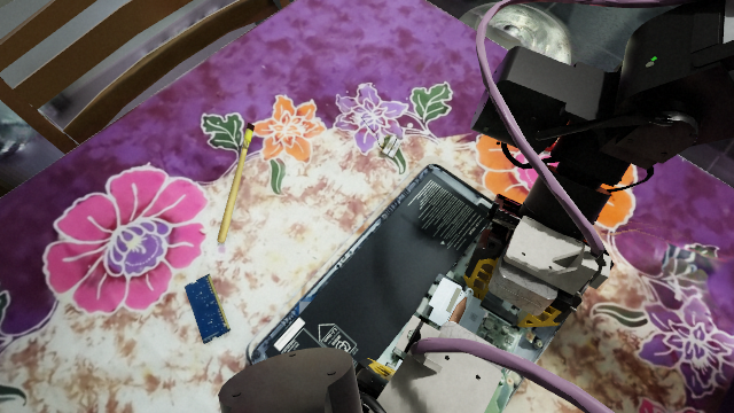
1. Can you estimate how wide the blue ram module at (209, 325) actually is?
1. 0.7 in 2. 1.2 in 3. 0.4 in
2
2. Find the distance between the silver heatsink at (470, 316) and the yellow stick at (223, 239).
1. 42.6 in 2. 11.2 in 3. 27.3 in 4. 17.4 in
2
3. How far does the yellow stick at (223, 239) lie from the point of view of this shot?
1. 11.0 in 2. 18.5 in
2
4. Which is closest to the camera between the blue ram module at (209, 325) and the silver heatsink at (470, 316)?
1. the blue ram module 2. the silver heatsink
2
